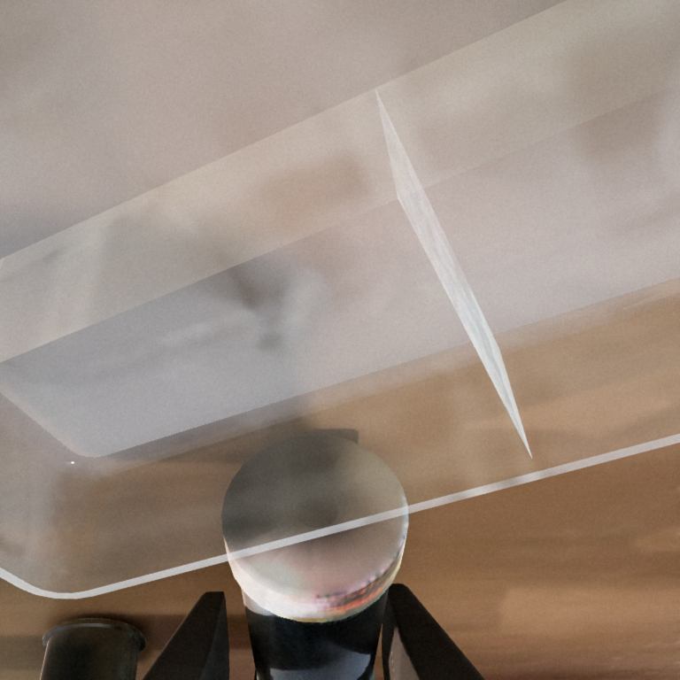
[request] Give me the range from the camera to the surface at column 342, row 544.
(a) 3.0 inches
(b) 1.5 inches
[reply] (a)
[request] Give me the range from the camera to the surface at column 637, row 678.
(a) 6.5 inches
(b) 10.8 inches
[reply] (a)
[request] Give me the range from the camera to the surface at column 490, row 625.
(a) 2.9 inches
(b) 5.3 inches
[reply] (b)
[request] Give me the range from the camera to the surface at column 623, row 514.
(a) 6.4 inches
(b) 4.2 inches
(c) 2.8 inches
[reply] (b)
